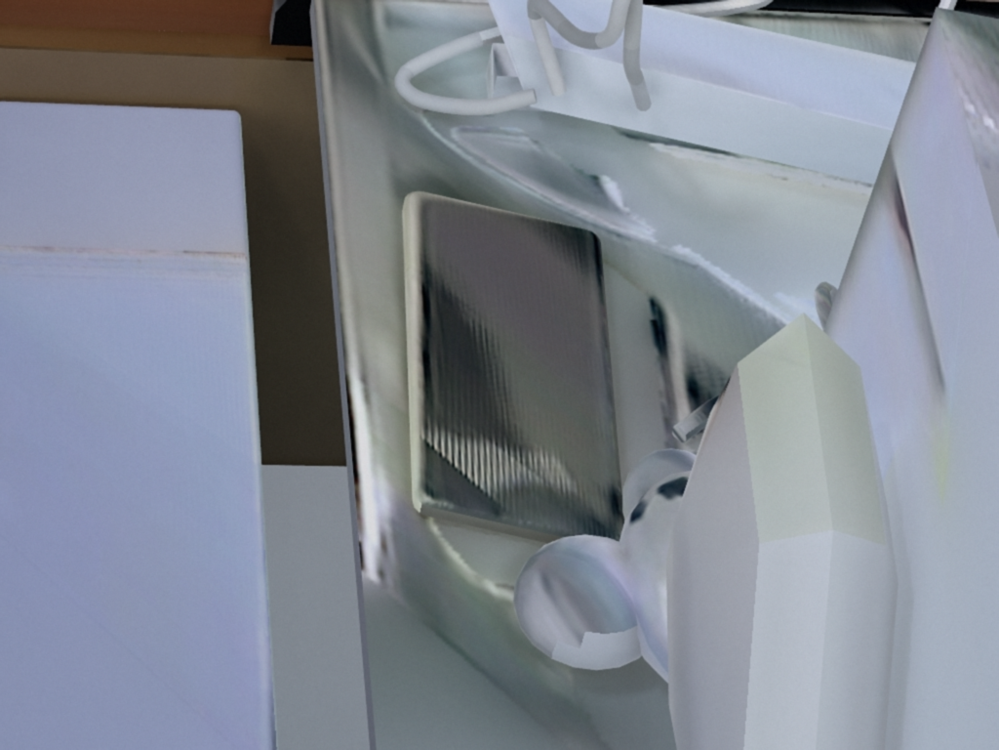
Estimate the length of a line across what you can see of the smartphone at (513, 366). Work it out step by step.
Real size ≈ 8.4 cm
Edge pixels: (408, 370), (610, 363)
Size in pixels = √((610 - 408)² + (370 - 363)²) = 202 px
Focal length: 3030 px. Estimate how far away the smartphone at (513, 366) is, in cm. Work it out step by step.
Distance = focal length · real size / size in pixels = 3030 · 8.4 / 202 = 126.0 cm
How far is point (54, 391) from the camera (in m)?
1.305
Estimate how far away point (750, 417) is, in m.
1.053
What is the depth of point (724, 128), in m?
1.300
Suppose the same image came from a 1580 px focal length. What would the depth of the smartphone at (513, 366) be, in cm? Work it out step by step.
Distance = focal length · real size / size in pixels = 1580 · 8.4 / 202 = 65.7 cm
